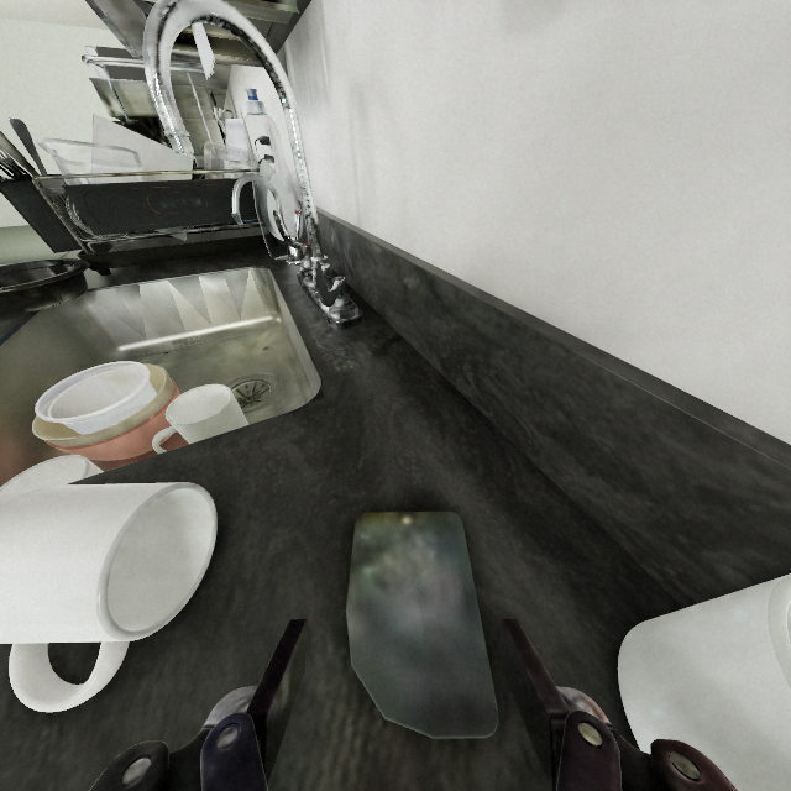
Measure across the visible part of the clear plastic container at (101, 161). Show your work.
True span ≈ 18.6 cm
Opposite edges: (50, 155), (143, 167)
Span in pixels = √((143 − 50)² + (167 − 155)²) = 94 px
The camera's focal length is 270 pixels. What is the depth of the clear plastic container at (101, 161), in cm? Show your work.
Depth = focal length × true span / span in pixels = 270 × 18.6 / 94 = 53.4 cm
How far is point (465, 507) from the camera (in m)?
0.193
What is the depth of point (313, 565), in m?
0.167
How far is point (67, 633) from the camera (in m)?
0.110
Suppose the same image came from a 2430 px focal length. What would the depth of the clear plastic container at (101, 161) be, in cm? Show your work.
Depth = focal length × true span / span in pixels = 2430 × 18.6 / 94 = 480.8 cm
